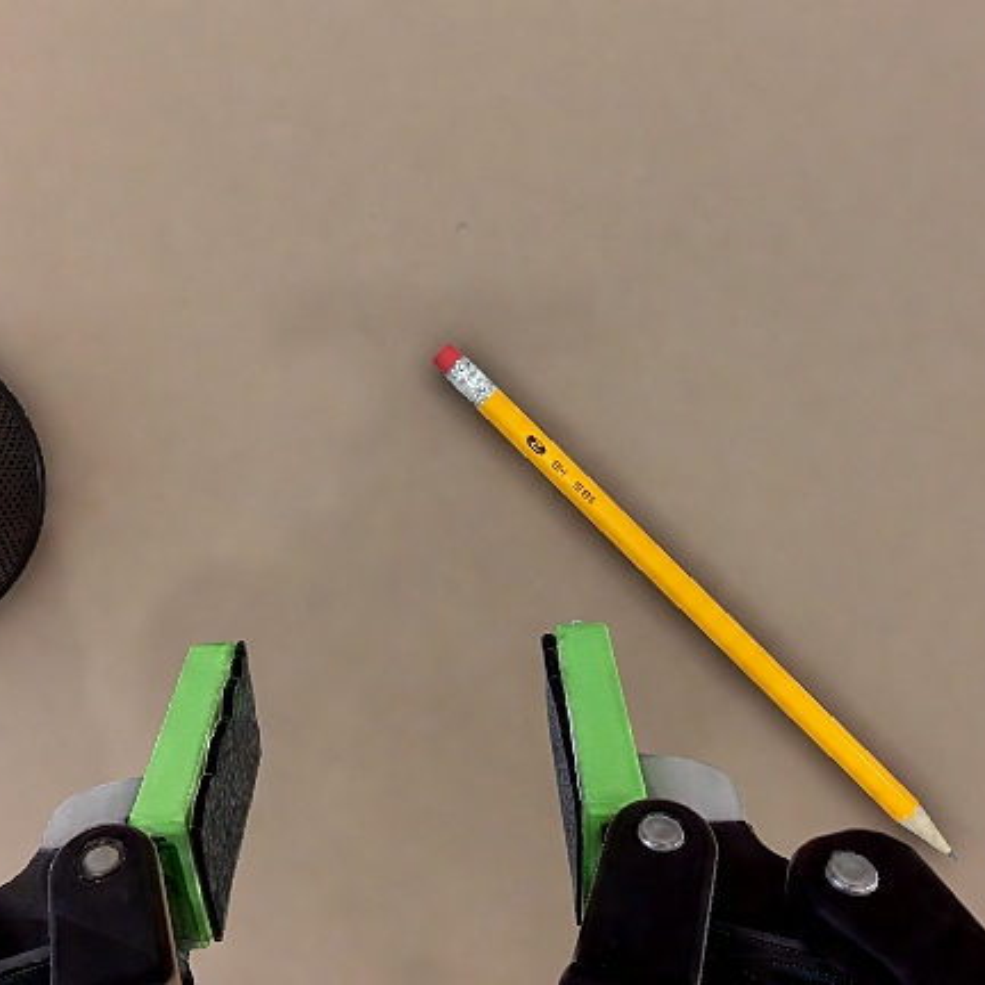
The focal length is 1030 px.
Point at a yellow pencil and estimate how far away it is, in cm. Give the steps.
Pixel: (883, 787)
Endpoints: (440, 352), (957, 860)
Size in pixels = sqrt((957 - 440)**2 + (860 - 352)**2) = 725 px
Actual size ~ 18.3 cm
Depth = focal length * actual size / size in pixels = 1030 * 18.3 / 725 = 26.0 cm
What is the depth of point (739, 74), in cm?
26.0
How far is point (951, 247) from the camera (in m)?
0.258
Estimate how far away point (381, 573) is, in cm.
27.2
